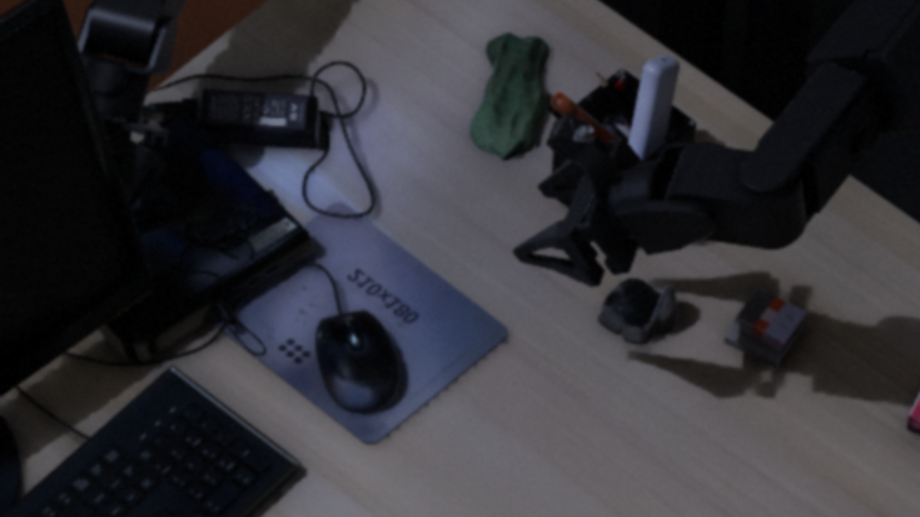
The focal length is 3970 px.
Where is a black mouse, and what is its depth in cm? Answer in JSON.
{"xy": [363, 339], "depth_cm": 346.1}
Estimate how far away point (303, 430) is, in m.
3.440
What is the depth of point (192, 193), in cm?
355.4
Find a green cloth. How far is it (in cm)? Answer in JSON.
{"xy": [516, 73], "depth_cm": 367.7}
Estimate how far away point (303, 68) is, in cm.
369.7
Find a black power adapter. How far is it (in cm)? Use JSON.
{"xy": [219, 117], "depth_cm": 361.8}
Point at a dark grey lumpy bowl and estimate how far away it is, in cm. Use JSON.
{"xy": [631, 319], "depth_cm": 352.4}
